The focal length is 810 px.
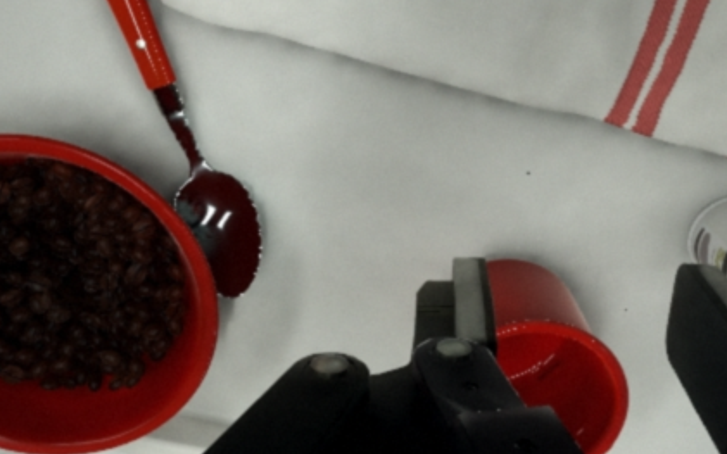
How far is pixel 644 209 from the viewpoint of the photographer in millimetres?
413

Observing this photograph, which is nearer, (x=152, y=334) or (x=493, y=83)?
(x=493, y=83)

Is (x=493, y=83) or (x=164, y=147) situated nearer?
(x=493, y=83)

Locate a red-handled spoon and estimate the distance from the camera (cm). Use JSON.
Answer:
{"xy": [223, 195], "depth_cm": 40.5}

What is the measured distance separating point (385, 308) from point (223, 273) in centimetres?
8.9

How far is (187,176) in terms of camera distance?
0.403 meters

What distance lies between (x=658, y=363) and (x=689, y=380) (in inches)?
12.59

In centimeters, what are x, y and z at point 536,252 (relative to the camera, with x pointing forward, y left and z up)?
(42.2, -9.0, -1.4)

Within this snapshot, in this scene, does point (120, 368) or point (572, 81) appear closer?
point (572, 81)

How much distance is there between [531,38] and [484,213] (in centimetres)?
9.3

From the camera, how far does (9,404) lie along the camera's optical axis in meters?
0.408

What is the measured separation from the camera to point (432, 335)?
0.137m

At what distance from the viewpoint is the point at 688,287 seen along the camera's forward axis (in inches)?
6.05

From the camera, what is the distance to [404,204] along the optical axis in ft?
1.346

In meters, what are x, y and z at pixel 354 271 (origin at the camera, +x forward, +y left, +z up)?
(0.425, 0.004, -0.024)

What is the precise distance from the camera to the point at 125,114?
0.390 metres

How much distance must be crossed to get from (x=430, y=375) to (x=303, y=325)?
1.072ft

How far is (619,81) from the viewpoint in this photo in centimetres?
37.3
